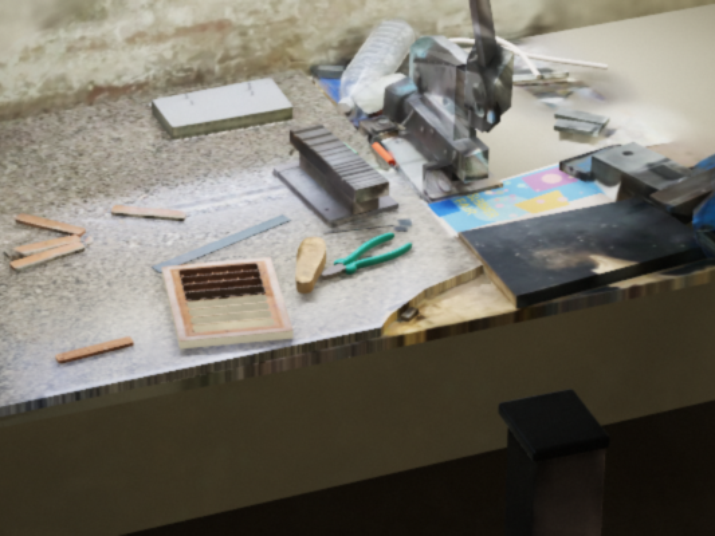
Q: Camera-to-clear plastic bottle seen at column 380, row 59 range?
A: 5.14 meters
Q: Estimate how far from the lens the dark grey machine seen at column 444, row 127 is.
A: 4.87 meters
Q: What is the distance between the camera and the black board seen at column 580, row 244?
A: 4.65 meters
Q: From this vantage point, how far off is the white rectangular block seen at column 196, row 110?
A: 5.03 meters
Q: The tan wooden block seen at column 303, row 276 is how far from the camera?
A: 4.53 meters
